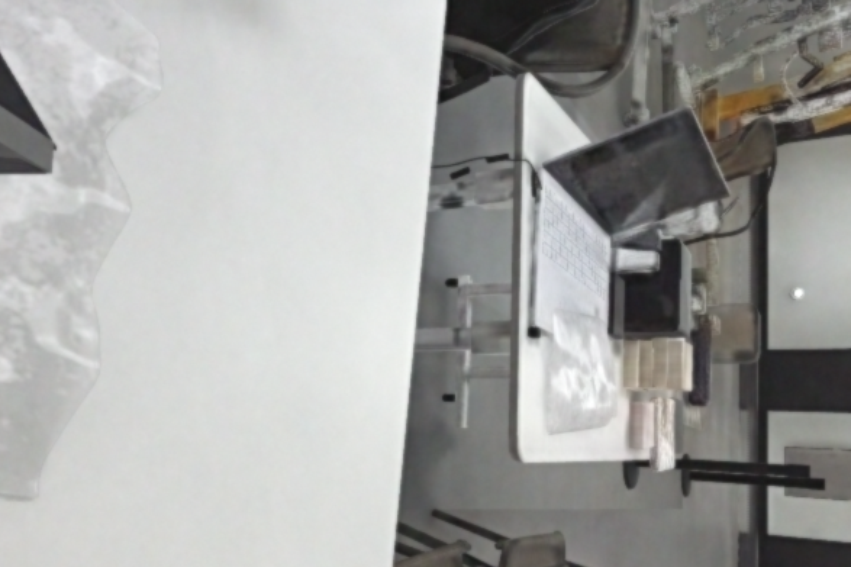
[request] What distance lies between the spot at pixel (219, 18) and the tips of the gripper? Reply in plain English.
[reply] Close to 36.5 cm.
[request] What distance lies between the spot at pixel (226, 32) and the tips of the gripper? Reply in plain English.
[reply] Close to 36.5 cm.
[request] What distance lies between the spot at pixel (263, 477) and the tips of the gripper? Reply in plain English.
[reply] Close to 33.5 cm.
